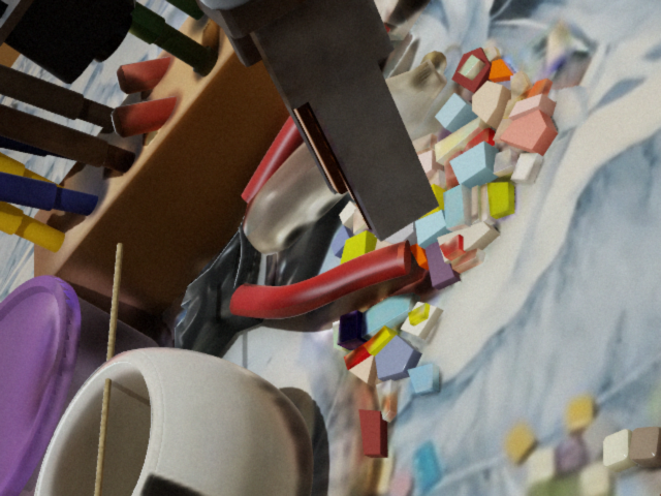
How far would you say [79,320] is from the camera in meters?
0.62

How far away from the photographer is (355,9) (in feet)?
0.81

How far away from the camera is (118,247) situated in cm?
58.7

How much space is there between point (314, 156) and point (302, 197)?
11.53 inches

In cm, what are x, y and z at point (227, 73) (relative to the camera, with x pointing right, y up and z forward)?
(-5.0, 8.5, 61.3)

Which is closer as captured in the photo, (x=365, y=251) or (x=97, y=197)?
(x=365, y=251)

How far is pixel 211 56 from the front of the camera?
2.021 feet

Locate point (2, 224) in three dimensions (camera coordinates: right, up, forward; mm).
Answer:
(-174, 12, 664)

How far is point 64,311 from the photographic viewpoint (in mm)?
625

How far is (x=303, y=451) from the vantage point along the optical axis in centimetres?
51.6

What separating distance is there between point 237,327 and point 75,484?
0.12 meters

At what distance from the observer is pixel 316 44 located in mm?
248

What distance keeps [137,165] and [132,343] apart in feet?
0.30

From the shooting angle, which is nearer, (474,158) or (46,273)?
(474,158)

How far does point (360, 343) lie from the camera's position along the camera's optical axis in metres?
0.53

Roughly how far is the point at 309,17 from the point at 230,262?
39.2 cm

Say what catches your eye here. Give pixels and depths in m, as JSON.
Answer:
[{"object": "red handled tile nippers", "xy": [208, 298], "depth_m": 0.630}, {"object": "loose white tile", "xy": [522, 173], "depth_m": 0.497}]

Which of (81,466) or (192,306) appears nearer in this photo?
(81,466)
